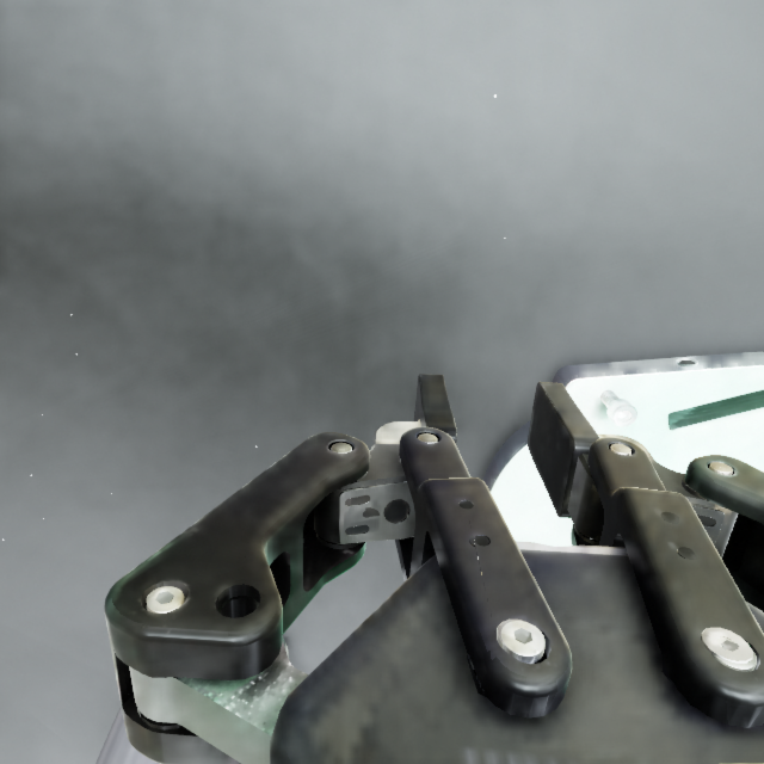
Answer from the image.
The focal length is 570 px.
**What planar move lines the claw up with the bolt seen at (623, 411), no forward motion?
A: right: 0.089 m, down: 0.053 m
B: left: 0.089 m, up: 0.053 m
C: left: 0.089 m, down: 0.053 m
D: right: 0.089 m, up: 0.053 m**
A: right: 0.089 m, down: 0.053 m

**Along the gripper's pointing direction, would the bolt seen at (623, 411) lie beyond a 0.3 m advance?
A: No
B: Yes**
A: No

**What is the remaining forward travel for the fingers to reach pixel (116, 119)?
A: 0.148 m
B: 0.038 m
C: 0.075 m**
A: 0.148 m

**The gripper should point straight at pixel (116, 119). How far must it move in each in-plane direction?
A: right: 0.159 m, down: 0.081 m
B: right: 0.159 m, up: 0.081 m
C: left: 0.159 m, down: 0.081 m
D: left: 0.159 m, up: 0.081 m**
D: left: 0.159 m, up: 0.081 m

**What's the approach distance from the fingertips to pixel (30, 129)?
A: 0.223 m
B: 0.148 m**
B: 0.148 m

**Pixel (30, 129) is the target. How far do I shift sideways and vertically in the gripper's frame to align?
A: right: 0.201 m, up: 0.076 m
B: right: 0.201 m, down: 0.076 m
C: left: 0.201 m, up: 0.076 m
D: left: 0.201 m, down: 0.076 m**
C: left: 0.201 m, up: 0.076 m

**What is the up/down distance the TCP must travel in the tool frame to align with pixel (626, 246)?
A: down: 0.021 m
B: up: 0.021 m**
B: up: 0.021 m

